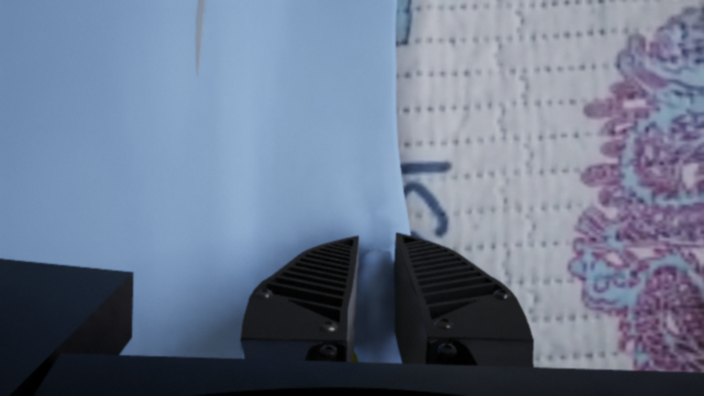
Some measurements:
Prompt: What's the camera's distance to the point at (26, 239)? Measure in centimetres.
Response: It's roughly 21.9 cm from the lens.

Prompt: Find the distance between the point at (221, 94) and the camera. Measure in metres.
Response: About 0.235 m.

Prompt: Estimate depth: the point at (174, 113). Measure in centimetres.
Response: It's roughly 23.0 cm from the lens.

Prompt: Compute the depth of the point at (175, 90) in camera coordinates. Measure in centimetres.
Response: Looks like 23.2 cm.

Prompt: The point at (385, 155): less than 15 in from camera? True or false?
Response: true

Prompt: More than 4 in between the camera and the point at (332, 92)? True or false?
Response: true

